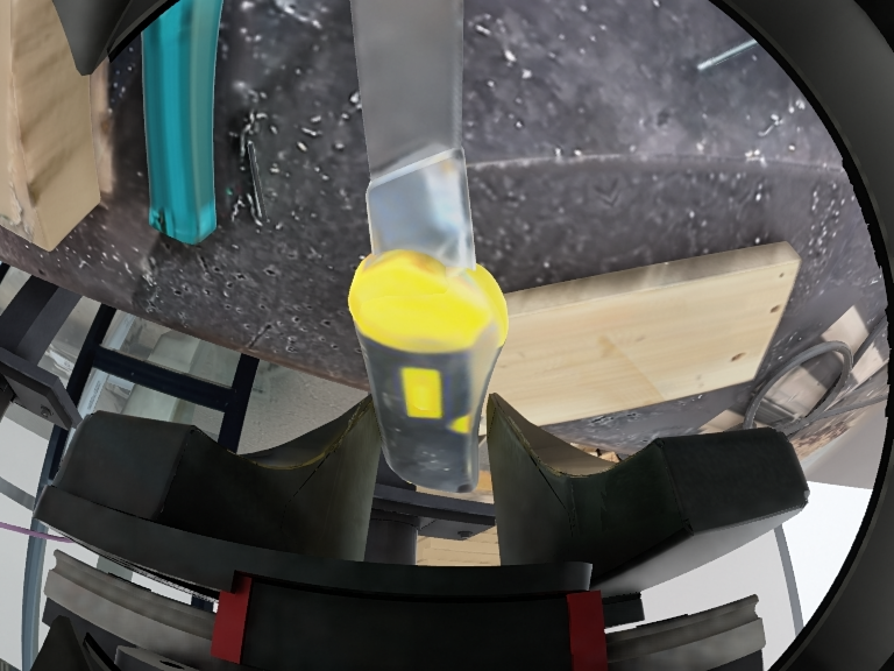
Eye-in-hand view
How far forward until the jaws are level with the long dark grey strip near (827, 347)? The approach-axis offset between the TCP and the long dark grey strip near (827, 347) is 0.052 m.
How far must the arm move sideways so the gripper is aligned with the long dark grey strip near (827, 347)? Measured sideways from the fingers, the position of the long dark grey strip near (827, 347) is 0.280 m right.
